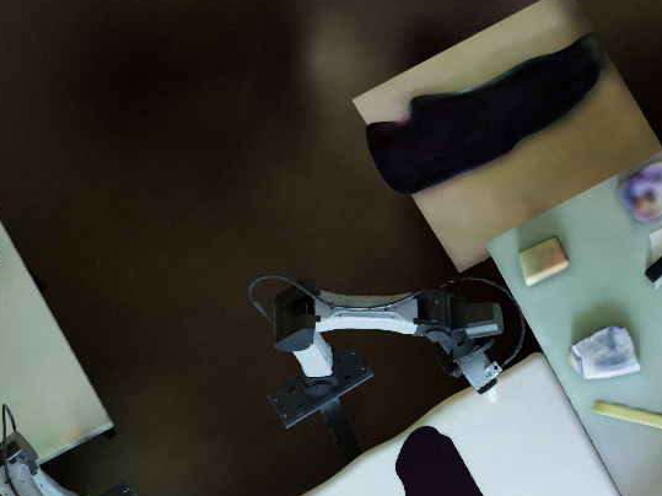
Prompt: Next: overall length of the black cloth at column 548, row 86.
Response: ~0.59 m

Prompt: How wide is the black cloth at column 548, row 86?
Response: ~0.19 m

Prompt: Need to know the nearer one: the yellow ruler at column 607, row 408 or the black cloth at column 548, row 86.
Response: the yellow ruler

